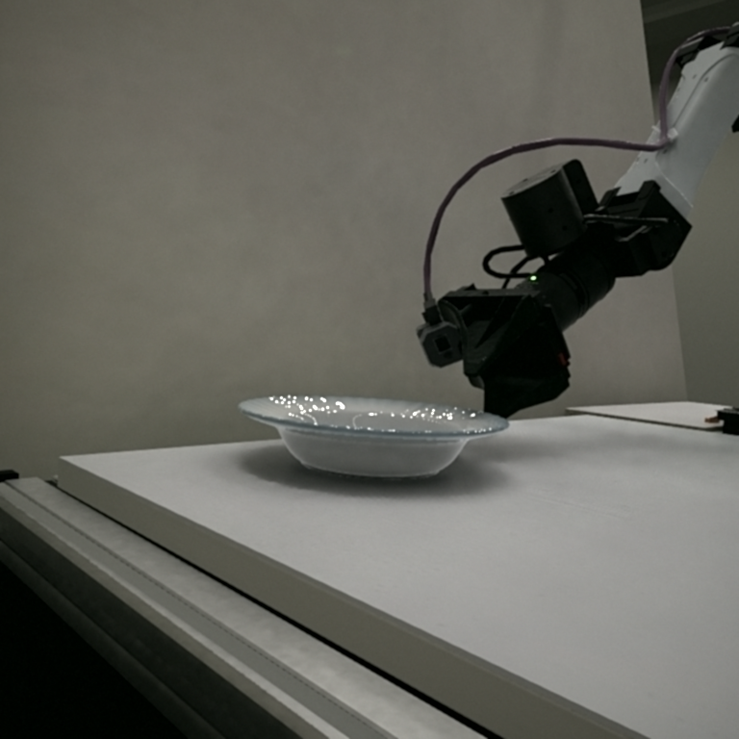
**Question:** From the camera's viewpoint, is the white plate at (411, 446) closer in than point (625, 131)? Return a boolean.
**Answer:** true

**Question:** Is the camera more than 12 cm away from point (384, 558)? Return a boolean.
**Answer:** true

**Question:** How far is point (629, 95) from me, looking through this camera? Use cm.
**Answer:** ~122.7 cm

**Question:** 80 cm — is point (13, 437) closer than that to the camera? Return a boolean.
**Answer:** true

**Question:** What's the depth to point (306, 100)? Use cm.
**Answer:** ~68.9 cm

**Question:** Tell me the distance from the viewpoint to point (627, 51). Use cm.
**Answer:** ~124.5 cm

